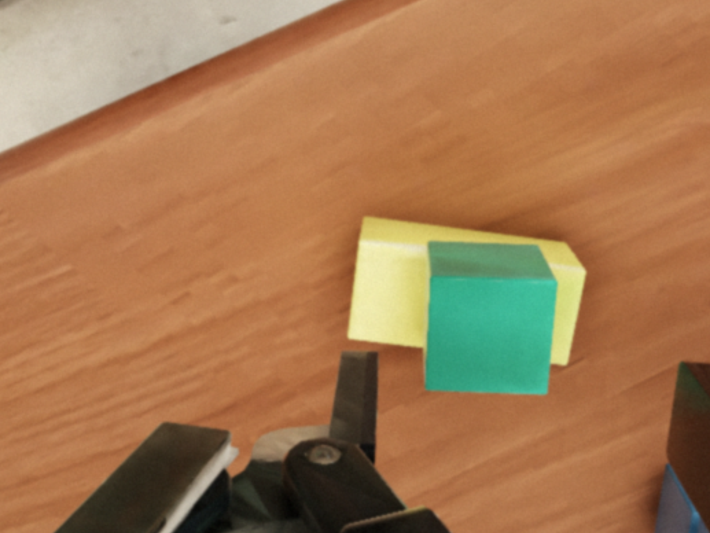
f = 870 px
Q: What's the depth to the spot at pixel 360,366?
A: 6.1 in.
Q: What is the depth value of the spot at pixel 172,374?
A: 10.7 in.
Q: Between the spot at pixel 396,275 and the spot at pixel 514,513, which is further from where the shot was taken?
A: The spot at pixel 514,513.
